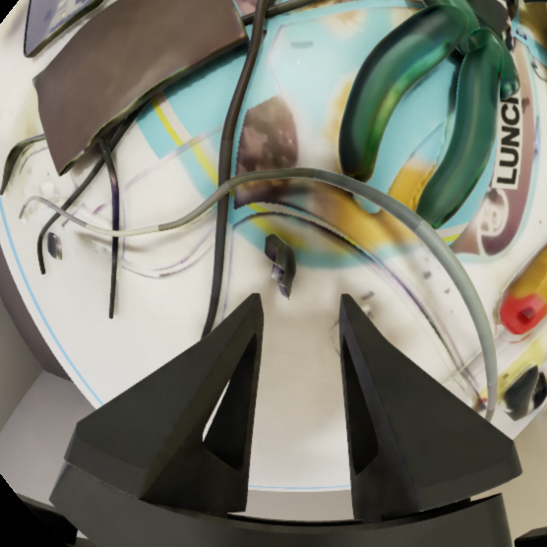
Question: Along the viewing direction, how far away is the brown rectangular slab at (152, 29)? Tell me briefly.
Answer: Close to 0.071 metres.

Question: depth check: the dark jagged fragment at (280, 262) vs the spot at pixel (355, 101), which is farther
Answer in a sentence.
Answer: The dark jagged fragment at (280, 262) is more distant.

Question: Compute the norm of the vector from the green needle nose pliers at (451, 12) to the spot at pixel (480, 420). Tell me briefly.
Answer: roughly 0.126 metres

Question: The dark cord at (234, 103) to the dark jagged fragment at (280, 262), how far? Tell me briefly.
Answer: Straight line: 0.071 metres.

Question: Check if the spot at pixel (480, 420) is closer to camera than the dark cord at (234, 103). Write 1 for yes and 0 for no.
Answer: 1

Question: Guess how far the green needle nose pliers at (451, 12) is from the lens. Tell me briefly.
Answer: Depth: 0.046 metres.

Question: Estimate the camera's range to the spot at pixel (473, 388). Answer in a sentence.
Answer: It's about 0.133 metres away.

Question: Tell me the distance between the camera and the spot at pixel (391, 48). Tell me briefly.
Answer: Around 0.059 metres.

